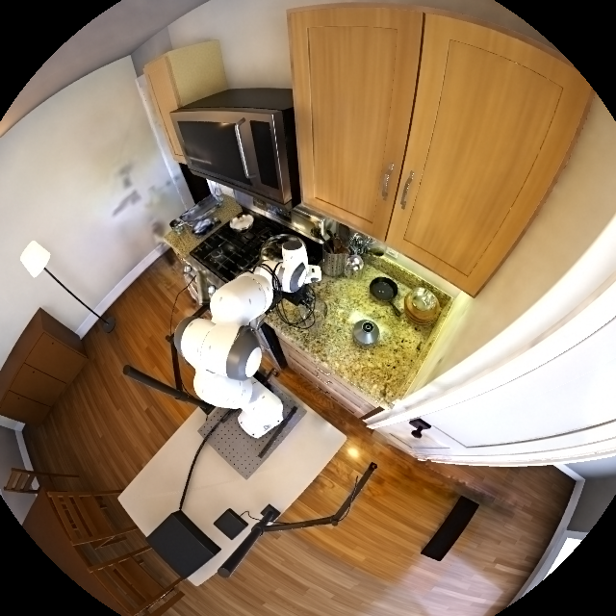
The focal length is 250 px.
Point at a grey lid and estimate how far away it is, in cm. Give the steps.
Pixel: (359, 332)
Endpoints: (356, 323), (375, 342)
Apparent size = sqrt((375 - 356)^2 + (342 - 323)^2) = 27 px
Physical size: about 13.0 cm
Distance from the camera = focal length * physical size / apparent size = 250 * 13.0 / 27 = 120.4 cm
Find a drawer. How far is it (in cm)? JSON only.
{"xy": [331, 396], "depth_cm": 172.6}
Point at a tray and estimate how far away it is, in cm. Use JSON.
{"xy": [207, 204], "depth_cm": 181.9}
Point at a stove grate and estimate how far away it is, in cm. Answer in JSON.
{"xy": [218, 230], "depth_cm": 160.9}
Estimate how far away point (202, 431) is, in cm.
101.4
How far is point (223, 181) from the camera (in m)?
1.038
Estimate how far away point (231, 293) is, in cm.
51.3
